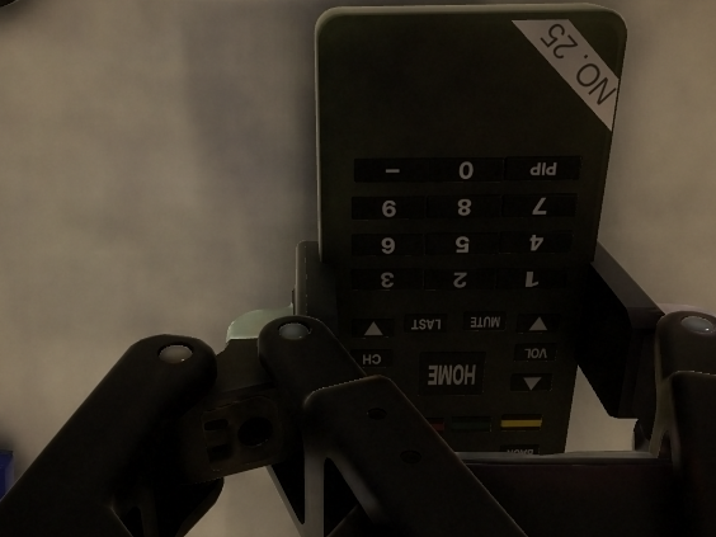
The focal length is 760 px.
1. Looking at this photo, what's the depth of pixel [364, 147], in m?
0.140 m
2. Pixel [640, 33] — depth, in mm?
166 mm
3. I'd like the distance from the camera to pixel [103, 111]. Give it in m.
0.165 m
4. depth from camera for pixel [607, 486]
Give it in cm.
9.4 cm
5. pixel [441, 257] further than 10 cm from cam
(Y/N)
Y
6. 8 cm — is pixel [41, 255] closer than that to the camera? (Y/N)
N
